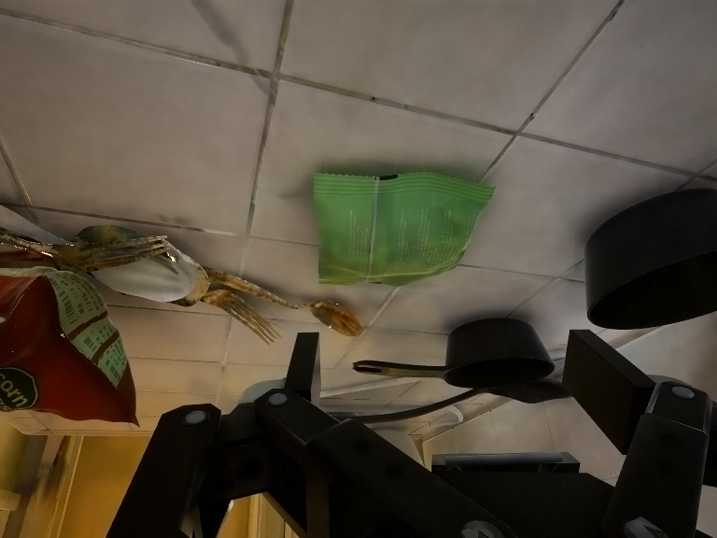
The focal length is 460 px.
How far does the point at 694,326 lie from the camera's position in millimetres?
382

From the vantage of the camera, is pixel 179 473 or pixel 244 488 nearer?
pixel 179 473

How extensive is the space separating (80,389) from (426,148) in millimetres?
252

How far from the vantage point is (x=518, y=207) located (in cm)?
25.9

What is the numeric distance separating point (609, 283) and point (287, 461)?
20.5cm

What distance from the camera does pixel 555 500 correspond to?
0.276 feet

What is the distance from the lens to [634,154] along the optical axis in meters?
0.23

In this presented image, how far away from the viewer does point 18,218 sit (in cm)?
23.1

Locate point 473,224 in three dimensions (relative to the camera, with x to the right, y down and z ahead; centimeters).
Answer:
(6.0, -2.3, 23.8)

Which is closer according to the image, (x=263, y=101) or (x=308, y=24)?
(x=308, y=24)

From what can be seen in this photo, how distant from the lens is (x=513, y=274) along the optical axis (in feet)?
1.07

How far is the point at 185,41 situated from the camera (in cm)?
16.5

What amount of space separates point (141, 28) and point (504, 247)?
0.747 feet

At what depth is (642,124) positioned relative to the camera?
21.0cm

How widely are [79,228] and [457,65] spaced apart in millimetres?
218

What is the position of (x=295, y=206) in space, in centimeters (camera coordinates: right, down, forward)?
(-3.4, -3.4, 24.9)
